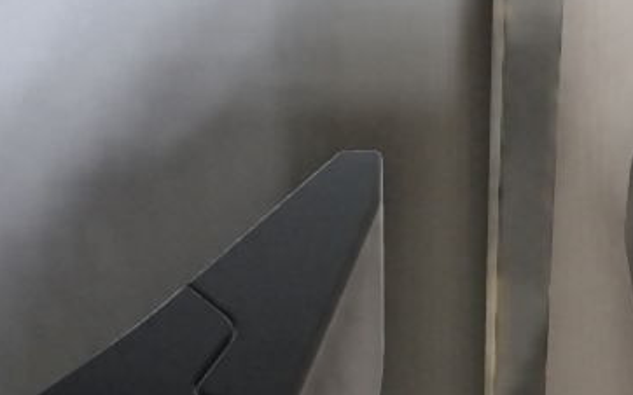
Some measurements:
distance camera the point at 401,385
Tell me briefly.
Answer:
Maybe 5.7 inches.
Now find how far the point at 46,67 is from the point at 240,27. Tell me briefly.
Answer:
I get 0.9 inches.
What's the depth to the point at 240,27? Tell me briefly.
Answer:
Roughly 5.1 inches.
